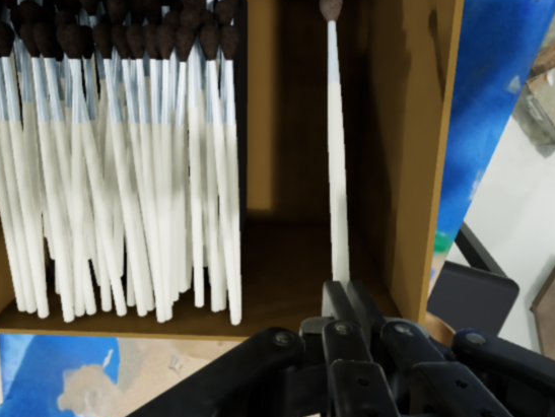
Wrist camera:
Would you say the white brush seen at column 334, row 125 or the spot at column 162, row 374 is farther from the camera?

The spot at column 162, row 374

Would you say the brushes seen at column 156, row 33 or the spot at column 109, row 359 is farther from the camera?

The spot at column 109, row 359

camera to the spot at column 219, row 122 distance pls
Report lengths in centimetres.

23.6 centimetres

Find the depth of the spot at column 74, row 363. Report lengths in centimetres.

53.9 centimetres

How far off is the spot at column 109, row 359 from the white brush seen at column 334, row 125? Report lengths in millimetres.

496 millimetres

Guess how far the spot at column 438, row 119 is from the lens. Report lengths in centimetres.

22.6 centimetres

